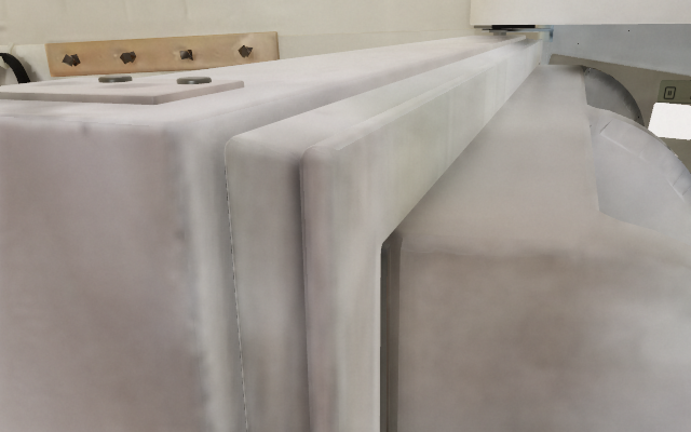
Where along the depth axis is the spot at (403, 309), counting from the camera? Round it.
=> 14cm
In this picture, how far from the camera is the spot at (510, 381)? Round it.
=> 14cm
When you look at this photo, can you tell me which of the two, the spot at (156, 204) or the spot at (378, 309), is positioned farther away from the camera that took it?
=> the spot at (378, 309)
